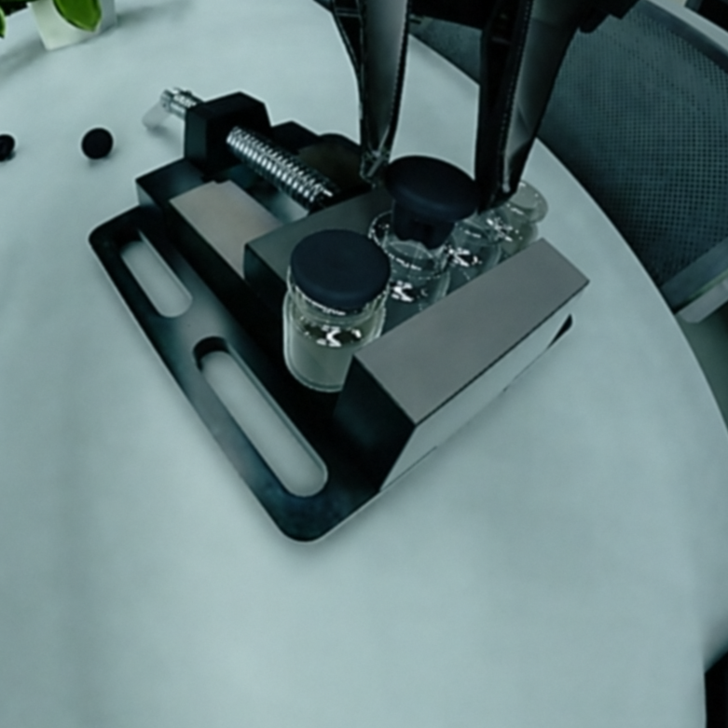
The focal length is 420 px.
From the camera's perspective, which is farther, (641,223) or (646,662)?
(641,223)

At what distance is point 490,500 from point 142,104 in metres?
0.312

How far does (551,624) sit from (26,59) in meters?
0.762

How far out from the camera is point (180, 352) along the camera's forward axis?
0.391 ft

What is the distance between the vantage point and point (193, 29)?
35.2 centimetres

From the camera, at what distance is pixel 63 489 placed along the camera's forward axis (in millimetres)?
99

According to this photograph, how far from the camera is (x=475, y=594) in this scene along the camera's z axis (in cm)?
10.4

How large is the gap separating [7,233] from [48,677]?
20.2cm

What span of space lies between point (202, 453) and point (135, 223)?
10.2 centimetres

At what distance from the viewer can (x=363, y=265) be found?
3.04 inches

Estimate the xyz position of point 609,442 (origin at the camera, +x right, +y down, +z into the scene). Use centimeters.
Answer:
(9.3, 2.6, 13.9)

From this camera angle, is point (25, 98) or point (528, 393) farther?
point (25, 98)

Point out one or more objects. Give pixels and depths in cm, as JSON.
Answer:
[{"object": "black bench vise", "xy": [224, 153], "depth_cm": 14.4}, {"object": "black rubber stopper", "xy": [452, 195], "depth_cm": 7.4}, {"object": "green potted plant", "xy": [82, 6], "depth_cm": 30.2}]

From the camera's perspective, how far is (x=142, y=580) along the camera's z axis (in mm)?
91

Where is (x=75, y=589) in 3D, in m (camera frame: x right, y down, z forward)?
(-0.079, 0.061, 0.085)

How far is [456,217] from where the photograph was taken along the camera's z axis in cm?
7.4

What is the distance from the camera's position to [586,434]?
138 millimetres
